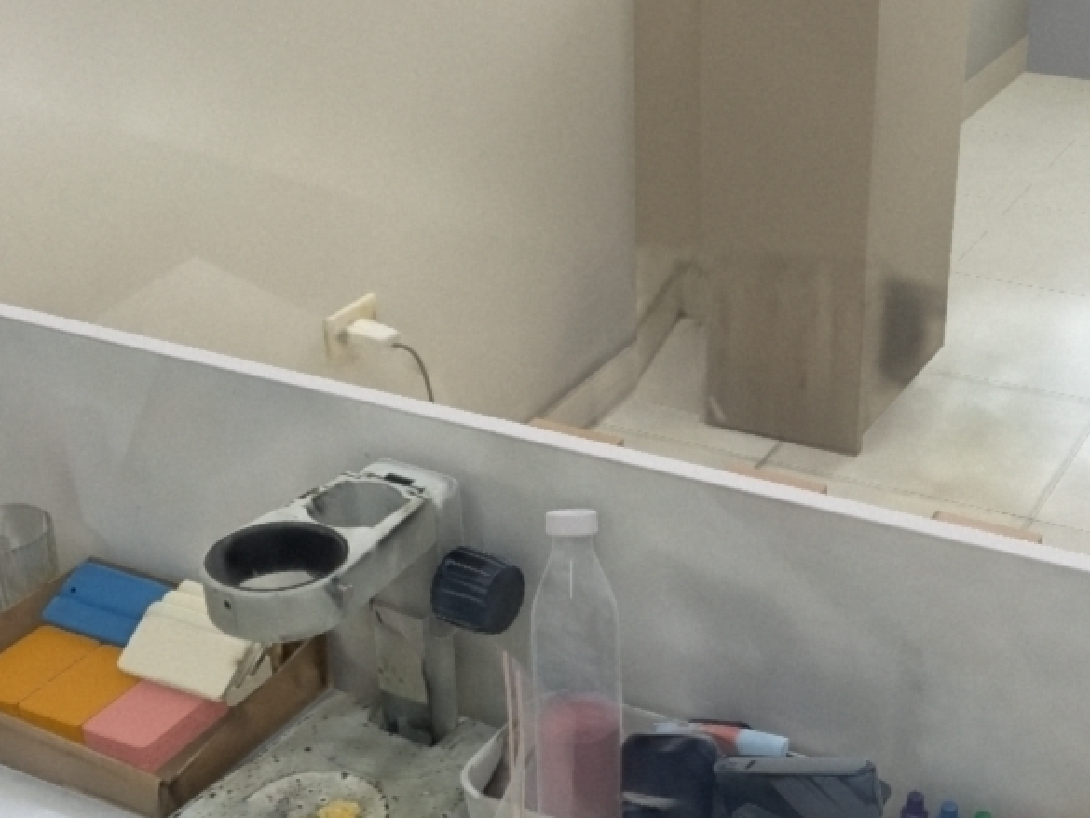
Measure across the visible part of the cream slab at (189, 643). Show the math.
Physical size ≈ 5.6 cm
Edges: (175, 687), (199, 613)
Size in pixels = √((199 − 175)² + (687 − 613)²) = 78 px
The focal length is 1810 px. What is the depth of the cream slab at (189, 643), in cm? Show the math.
Depth = focal length × physical size / size in pixels = 1810 × 5.6 / 78 = 129.9 cm
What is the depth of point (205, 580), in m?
1.030
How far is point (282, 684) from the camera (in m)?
1.245
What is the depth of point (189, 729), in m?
1.232
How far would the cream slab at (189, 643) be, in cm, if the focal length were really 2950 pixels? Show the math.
Depth = focal length × physical size / size in pixels = 2950 × 5.6 / 78 = 211.8 cm
